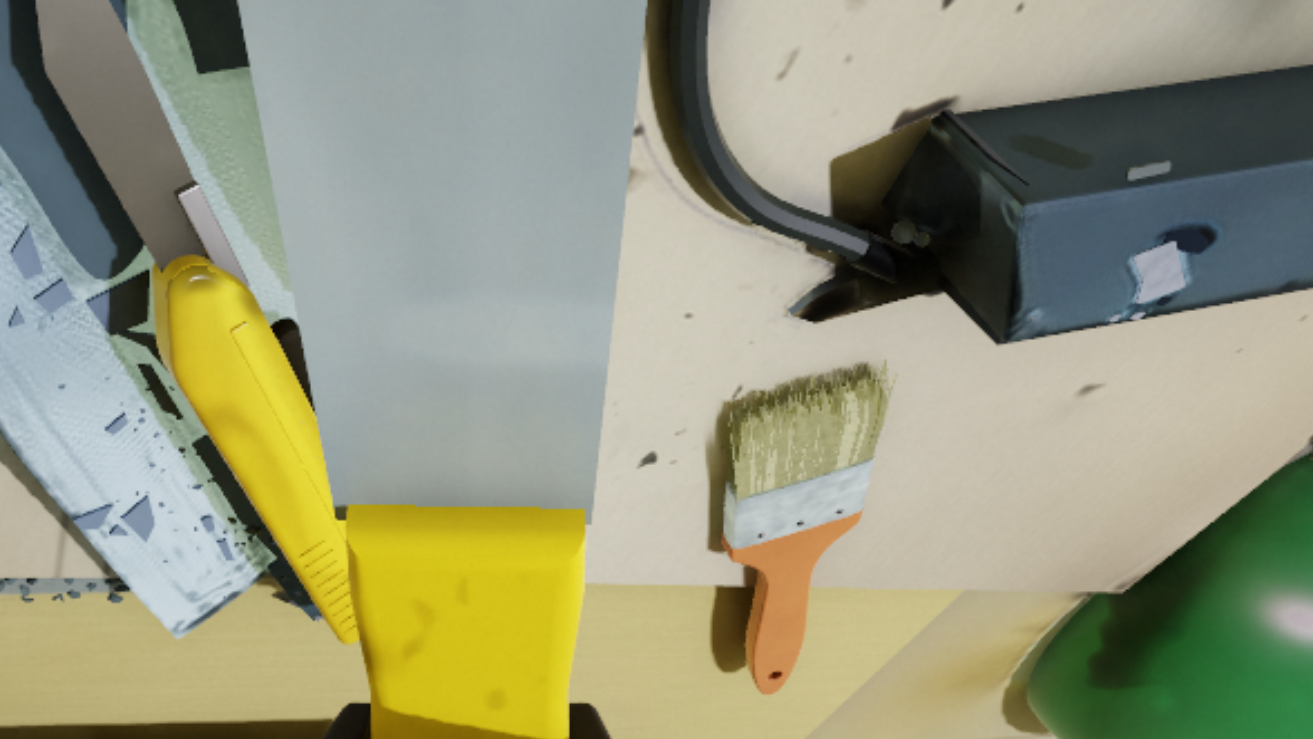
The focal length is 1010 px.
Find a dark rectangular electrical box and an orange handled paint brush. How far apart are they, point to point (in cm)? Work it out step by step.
Dark rectangular electrical box: at (1099, 244), depth ≈ 26.1 cm
Orange handled paint brush: at (782, 461), depth ≈ 35.3 cm
Offset in the image plane ≈ 7.9 cm
Depth offset = 35.3 - 26.1 = 9.2 cm
Total distance = √(offset in the image plane² + depth offset²) = √(7.9² + 9.2²) = 12.1 cm
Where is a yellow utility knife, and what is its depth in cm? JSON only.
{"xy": [195, 269], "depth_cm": 22.2}
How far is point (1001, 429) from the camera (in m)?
0.395
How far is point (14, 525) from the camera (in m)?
0.292
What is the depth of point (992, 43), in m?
0.258
